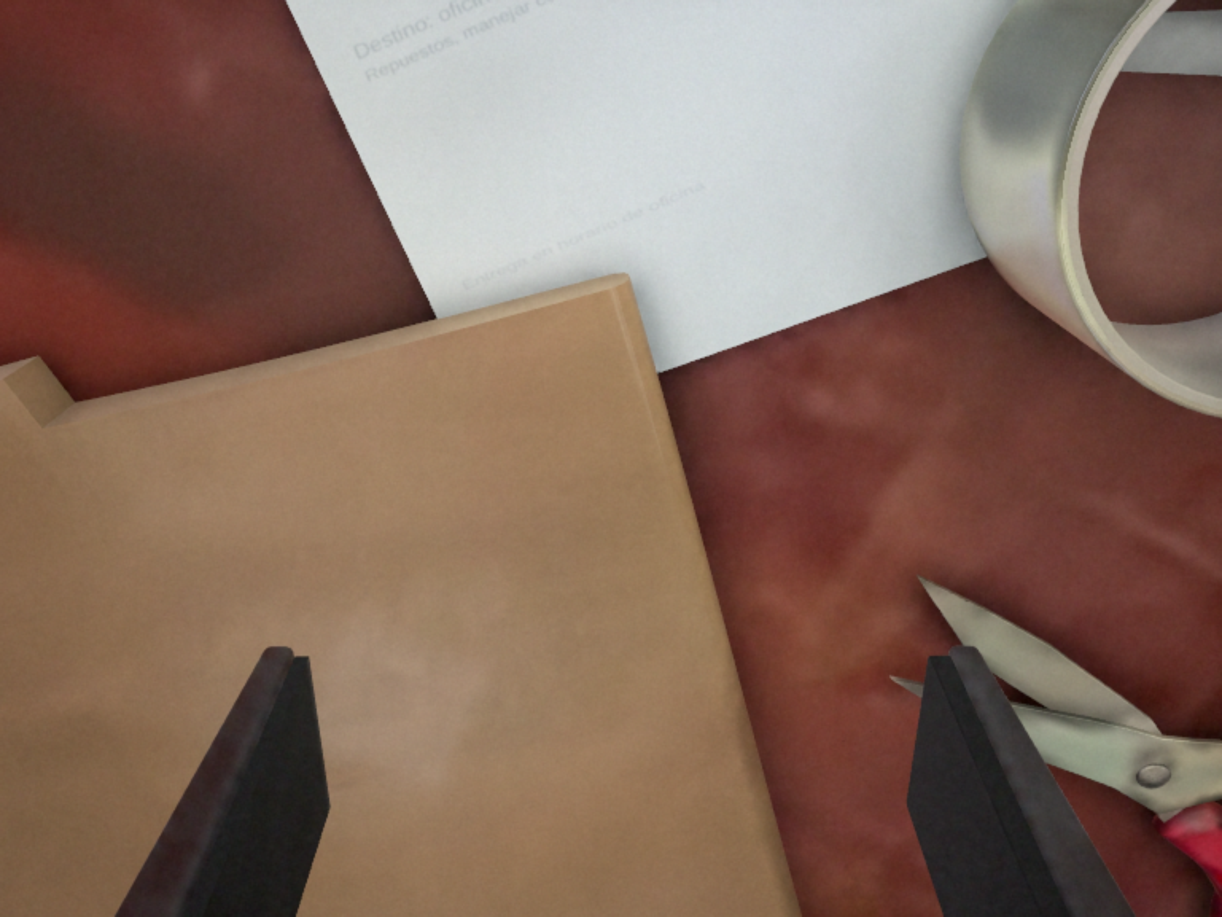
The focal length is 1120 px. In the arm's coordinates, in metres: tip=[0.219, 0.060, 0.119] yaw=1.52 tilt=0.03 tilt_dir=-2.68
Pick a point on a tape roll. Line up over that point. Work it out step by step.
Tape roll: at (1028, 202)
Spot straight below the gripper: (624, 485)
Error right in the picture ≈ 0.070 m
Error up in the picture ≈ 0.066 m
Picture right, in the arm's axes = (cos(yaw), sin(yaw)) = (cos(1.52), sin(1.52)) = (0.051, 0.999)
Picture up, in the arm's axes = (-sin(yaw), cos(yaw)) = (-0.999, 0.051)
Move = error right × picture right + error up × picture up = 0.070 × (0.051, 0.999) + 0.066 × (-0.999, 0.051) = (-0.062, 0.073) m
Target = tip + move = (0.219, 0.060) + (-0.062, 0.073) = (0.157, 0.133) m
Length of the move = √((-0.062)² + 0.073²) = 0.096 m
Lined up before moving (within 0.02 m)? 0.096 ≥ 0.02, so no
